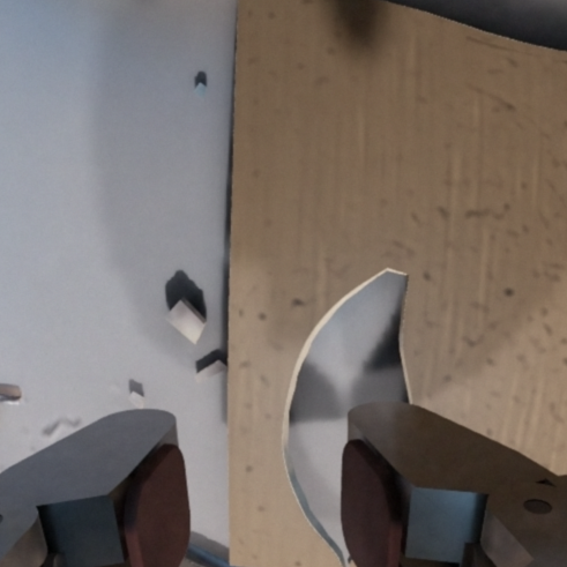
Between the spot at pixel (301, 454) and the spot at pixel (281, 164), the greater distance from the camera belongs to the spot at pixel (301, 454).
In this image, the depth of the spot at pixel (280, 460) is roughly 18.6 centimetres.
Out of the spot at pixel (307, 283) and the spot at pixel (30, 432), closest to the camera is the spot at pixel (307, 283).
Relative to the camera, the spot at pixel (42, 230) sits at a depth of 19.9 centimetres.
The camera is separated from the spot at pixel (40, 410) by 21.7 centimetres.
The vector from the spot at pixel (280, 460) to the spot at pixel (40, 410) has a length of 11.2 centimetres.
